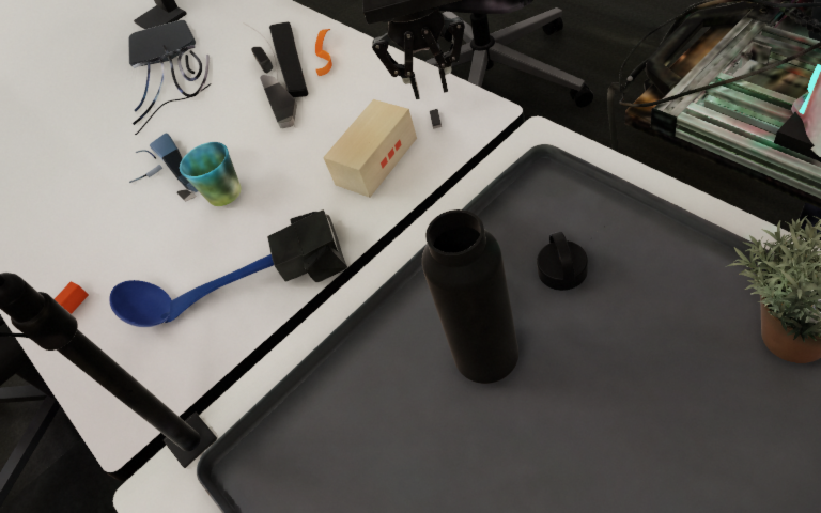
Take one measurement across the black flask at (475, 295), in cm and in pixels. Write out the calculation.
True span ~ 7.1 cm
Edges: (436, 308), (506, 285)
Span in pixels = sqrt((506 - 436)**2 + (308 - 285)**2) = 74 px
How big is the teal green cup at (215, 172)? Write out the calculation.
True span ~ 9.7 cm
Edges: (192, 148), (238, 196)
Span in pixels = sqrt((238 - 192)**2 + (196 - 148)**2) = 66 px
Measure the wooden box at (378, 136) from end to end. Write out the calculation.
True span ~ 15.1 cm
Edges: (339, 186), (403, 106)
Span in pixels = sqrt((403 - 339)**2 + (186 - 106)**2) = 102 px
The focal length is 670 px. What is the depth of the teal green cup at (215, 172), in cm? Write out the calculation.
Distance = focal length * true span / span in pixels = 670 * 9.7 / 66 = 98.5 cm
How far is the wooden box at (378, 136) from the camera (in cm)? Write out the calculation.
Distance = focal length * true span / span in pixels = 670 * 15.1 / 102 = 99.2 cm
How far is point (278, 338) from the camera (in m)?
0.880
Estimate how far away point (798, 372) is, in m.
0.688
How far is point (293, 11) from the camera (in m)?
1.330
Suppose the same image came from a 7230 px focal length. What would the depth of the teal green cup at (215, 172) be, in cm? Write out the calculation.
Distance = focal length * true span / span in pixels = 7230 * 9.7 / 66 = 1062.6 cm
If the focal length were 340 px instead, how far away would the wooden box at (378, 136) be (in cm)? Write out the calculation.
Distance = focal length * true span / span in pixels = 340 * 15.1 / 102 = 50.3 cm
